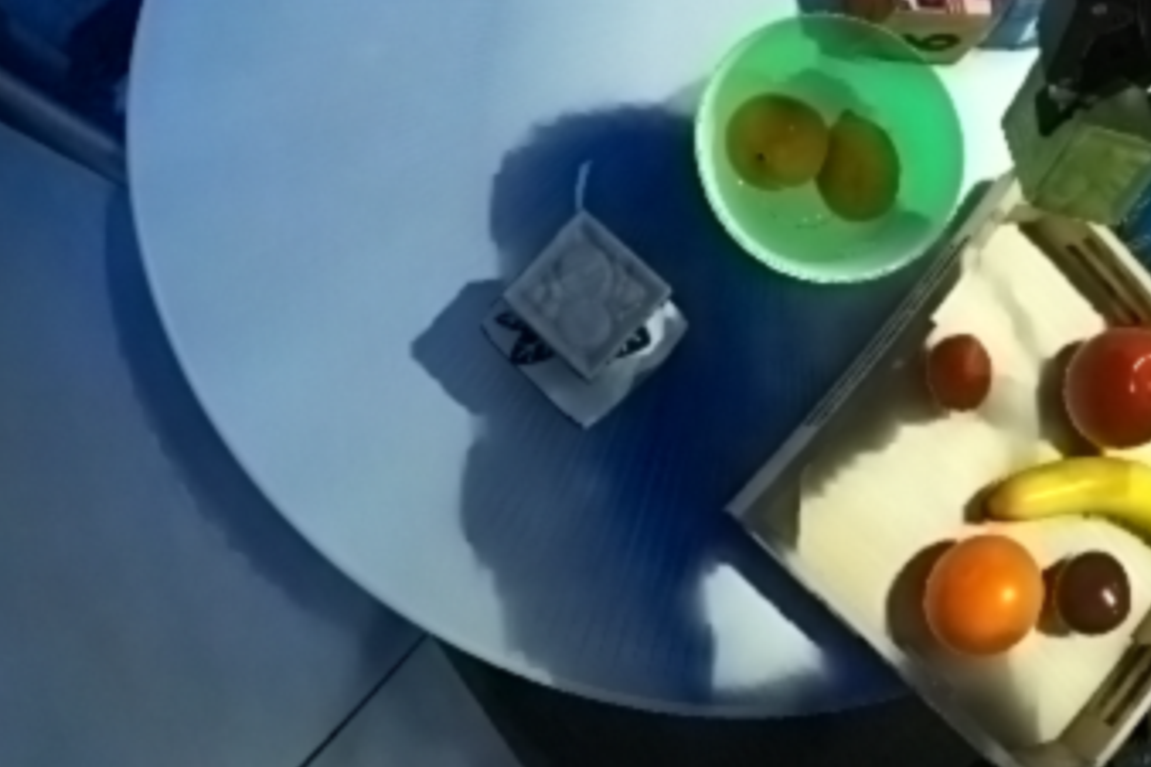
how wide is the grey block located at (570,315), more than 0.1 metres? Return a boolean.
false
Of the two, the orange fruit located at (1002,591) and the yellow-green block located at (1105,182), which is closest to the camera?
the yellow-green block
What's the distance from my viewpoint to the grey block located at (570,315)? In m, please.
0.351 metres
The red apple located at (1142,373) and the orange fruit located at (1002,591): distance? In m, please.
0.150 metres
